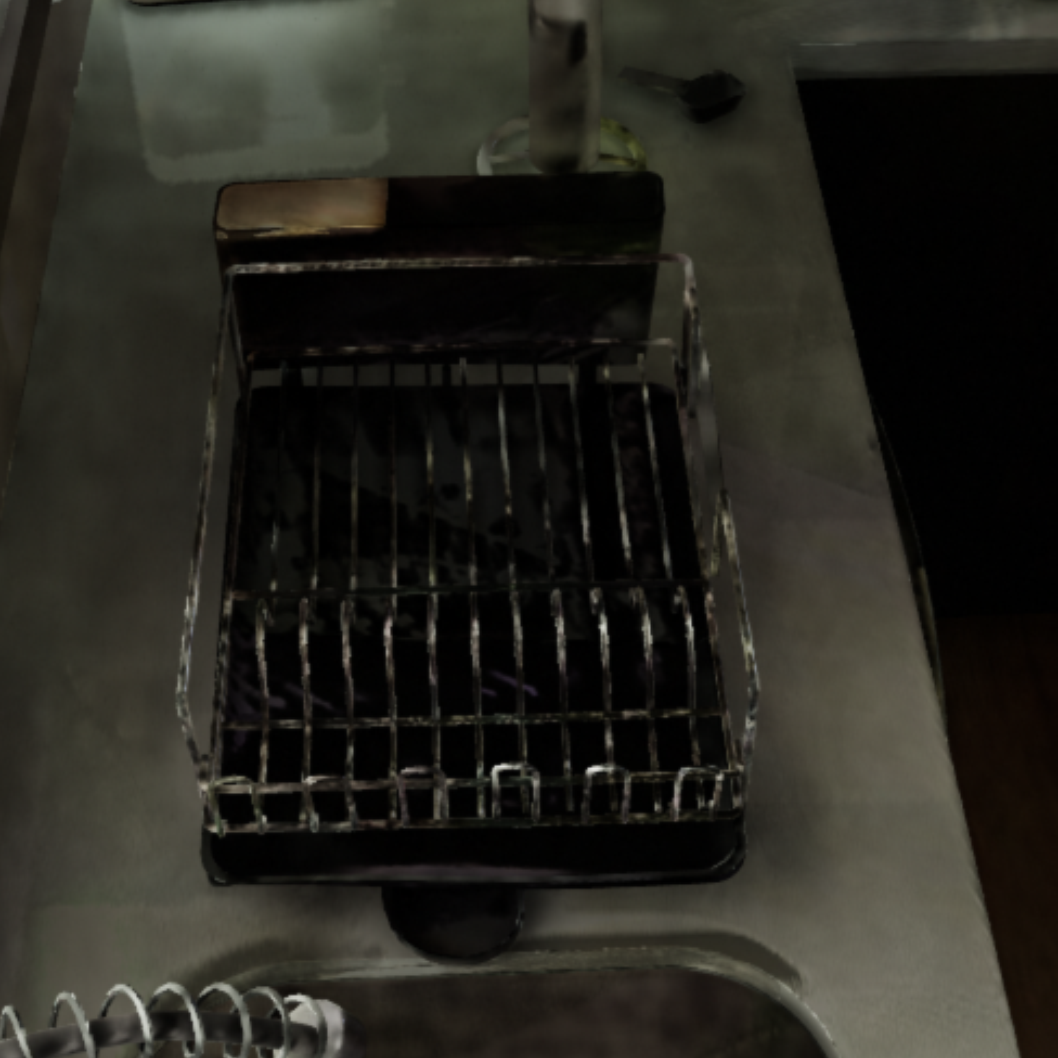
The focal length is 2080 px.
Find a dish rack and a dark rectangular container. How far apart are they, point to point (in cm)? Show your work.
Dish rack: pixel (491, 560), depth ≈ 135.3 cm
Dark rectangular container: pixel (478, 207), depth ≈ 142.2 cm
Gap across the image ≈ 24.1 cm
Depth gap = 142.2 - 135.3 = 6.9 cm
Distance = √(gap across the image² + depth gap²) = √(24.1² + 6.9²) = 25.1 cm
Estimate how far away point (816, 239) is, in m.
1.666
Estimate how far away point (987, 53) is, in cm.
187.2
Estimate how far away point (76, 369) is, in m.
1.556
